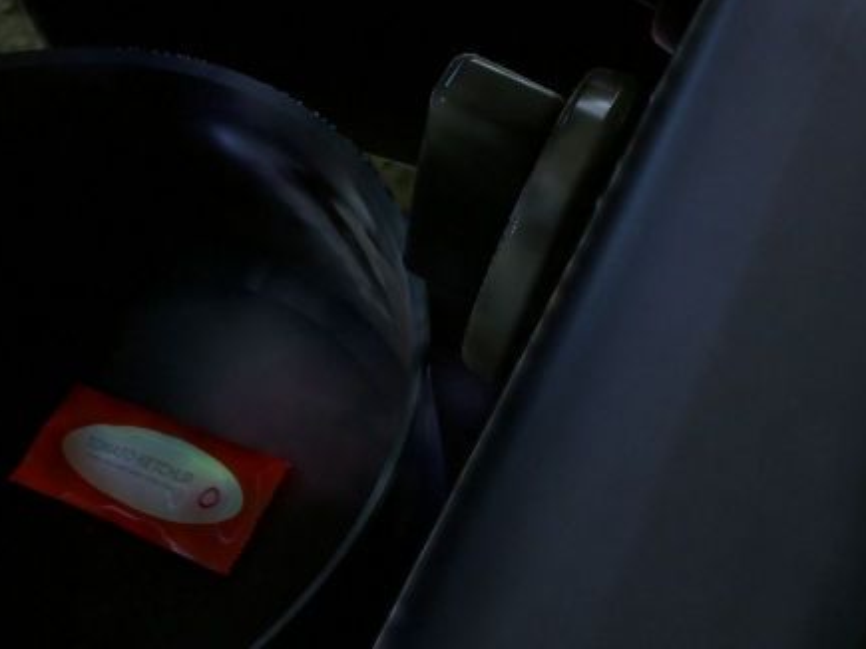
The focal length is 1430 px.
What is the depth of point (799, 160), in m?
0.114
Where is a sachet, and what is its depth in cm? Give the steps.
Position in the image: (114, 478)
Opposite edges: (124, 527), (171, 420)
Apparent size = sqrt((171 - 124)^2 + (527 - 420)^2) = 117 px
Actual size ≈ 3.4 cm
Depth = focal length * actual size / apparent size = 1430 * 3.4 / 117 = 41.6 cm
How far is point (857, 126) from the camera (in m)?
0.116
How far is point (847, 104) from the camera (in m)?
0.117
